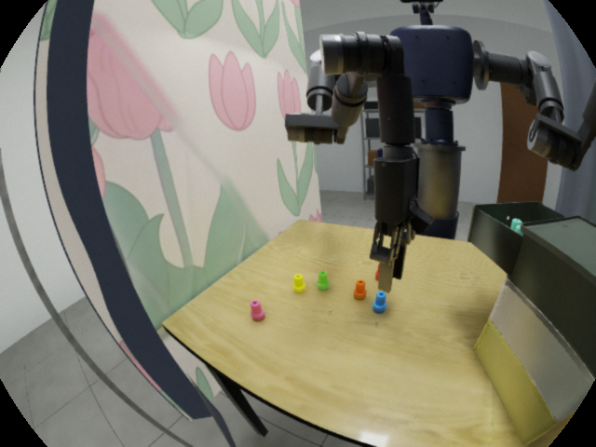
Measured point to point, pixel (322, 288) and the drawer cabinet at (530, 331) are 384 millimetres apart.
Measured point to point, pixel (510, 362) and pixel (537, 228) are 173 millimetres apart.
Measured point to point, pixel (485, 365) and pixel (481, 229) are 207 millimetres apart.
